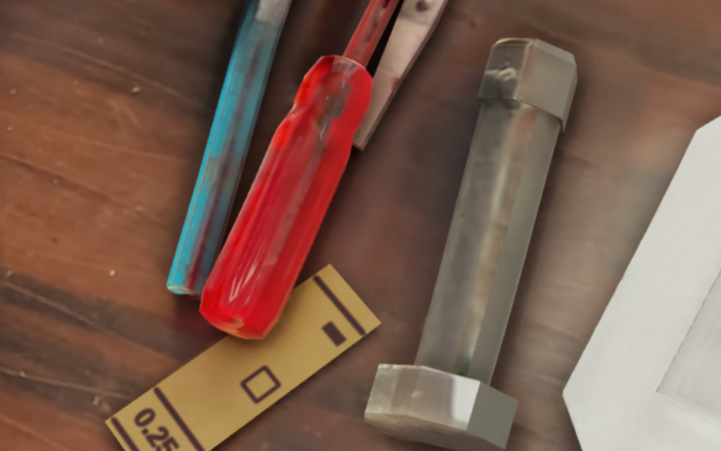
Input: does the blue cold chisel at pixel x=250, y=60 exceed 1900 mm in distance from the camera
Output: no
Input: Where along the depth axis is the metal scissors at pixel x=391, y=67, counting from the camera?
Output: approx. 1075 mm
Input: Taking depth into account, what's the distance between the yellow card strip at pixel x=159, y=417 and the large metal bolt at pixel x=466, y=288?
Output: approx. 123 mm
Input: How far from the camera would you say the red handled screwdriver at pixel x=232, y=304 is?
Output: approx. 1038 mm
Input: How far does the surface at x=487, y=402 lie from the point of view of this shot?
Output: approx. 1004 mm
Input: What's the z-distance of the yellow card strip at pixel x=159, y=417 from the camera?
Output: approx. 1057 mm
